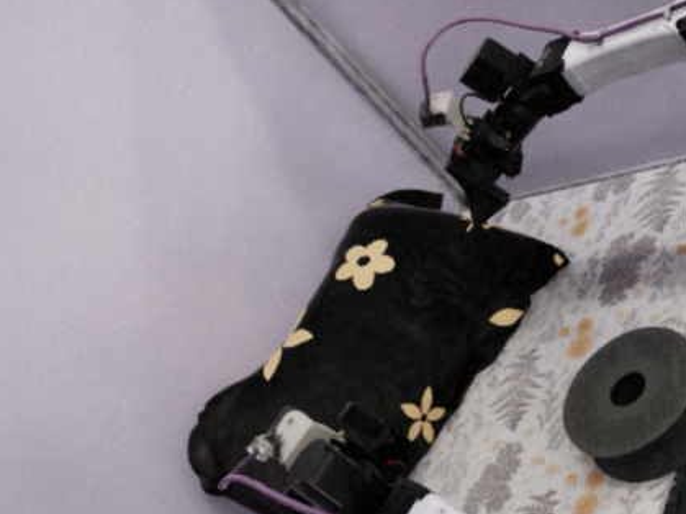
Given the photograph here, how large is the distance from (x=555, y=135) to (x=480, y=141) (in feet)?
1.714

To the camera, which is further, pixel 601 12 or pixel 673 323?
pixel 601 12

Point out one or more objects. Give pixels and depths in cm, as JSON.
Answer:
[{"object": "dark grey round spool", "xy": [652, 400], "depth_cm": 116.1}]

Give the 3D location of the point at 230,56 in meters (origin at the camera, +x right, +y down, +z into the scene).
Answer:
(-0.195, -0.351, 1.726)

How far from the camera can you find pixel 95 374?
150.8 cm

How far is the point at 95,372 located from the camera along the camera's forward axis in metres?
1.508

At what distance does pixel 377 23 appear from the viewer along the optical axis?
175.2 centimetres

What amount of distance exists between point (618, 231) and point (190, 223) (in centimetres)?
71.3

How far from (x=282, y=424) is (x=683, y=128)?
0.944 m

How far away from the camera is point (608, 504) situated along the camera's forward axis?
1.192m

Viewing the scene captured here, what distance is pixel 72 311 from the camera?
150.0 cm

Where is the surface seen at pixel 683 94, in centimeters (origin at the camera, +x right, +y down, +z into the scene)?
(56.0, -26.9, 153.4)

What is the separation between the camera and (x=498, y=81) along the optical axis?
4.005 feet

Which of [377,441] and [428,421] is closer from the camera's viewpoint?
[377,441]

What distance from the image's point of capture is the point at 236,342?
1.660m

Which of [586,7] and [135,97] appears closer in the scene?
[586,7]

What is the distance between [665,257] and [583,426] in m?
0.352

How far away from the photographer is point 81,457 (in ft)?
4.847
